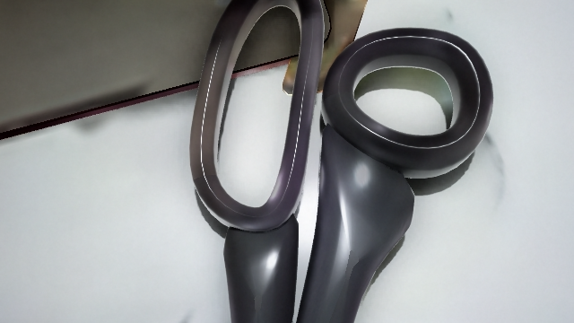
Pick the farther one: the black handled scissors near (358,202) or point (46,87).
point (46,87)
I'd like the distance from the camera to point (139,27). I need it in centimetres.
18.3
Along the viewing direction, how far away is point (48,11), in centimetres?
18.5
